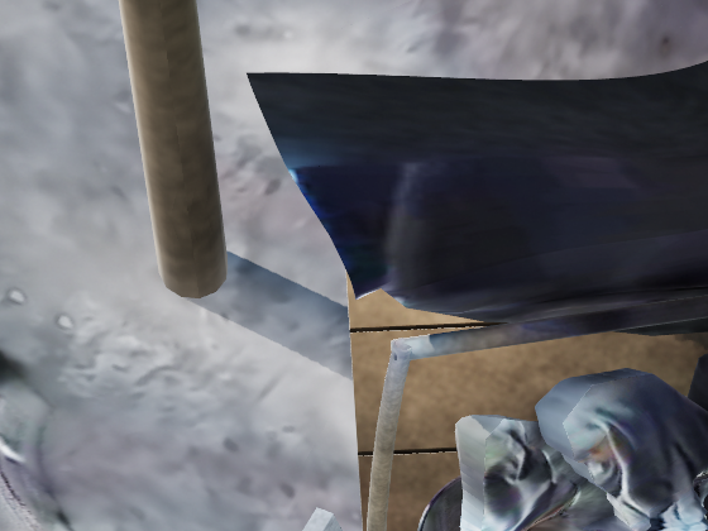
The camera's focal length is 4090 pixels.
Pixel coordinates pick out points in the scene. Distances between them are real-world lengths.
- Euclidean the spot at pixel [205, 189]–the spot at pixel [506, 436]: 1.5 metres
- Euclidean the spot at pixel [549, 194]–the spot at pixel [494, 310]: 0.3 metres
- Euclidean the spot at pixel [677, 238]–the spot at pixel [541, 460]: 0.3 metres
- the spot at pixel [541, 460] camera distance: 4.3 metres
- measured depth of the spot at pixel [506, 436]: 4.2 metres
